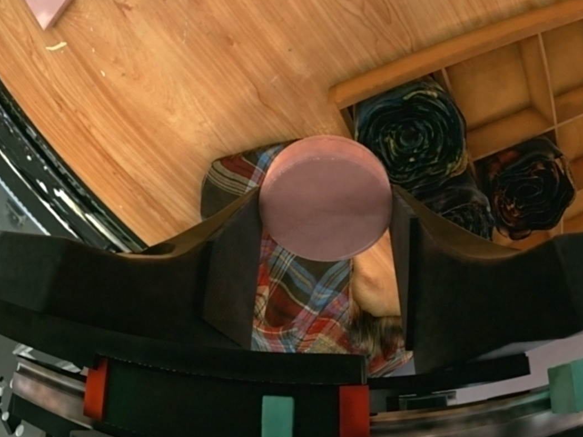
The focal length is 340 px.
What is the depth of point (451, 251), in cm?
7.5
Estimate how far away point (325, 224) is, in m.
0.14
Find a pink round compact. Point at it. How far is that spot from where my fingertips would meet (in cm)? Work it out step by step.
Where the fingertips would meet: at (325, 182), depth ≈ 14.5 cm
Pink round compact: at (352, 194), depth ≈ 13.3 cm
Ahead = object depth - fingertip depth = 13.3 - 14.5 = -1.2 cm
Right of the fingertips ≈ 1.1 cm
Down from the fingertips ≈ 0.5 cm
Straight-line distance = sqrt(ahead^2 + right^2 + down^2) = sqrt((-1.2)^2 + 1.1^2 + 0.5^2) = 1.7 cm
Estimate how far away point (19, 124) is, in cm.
31.7
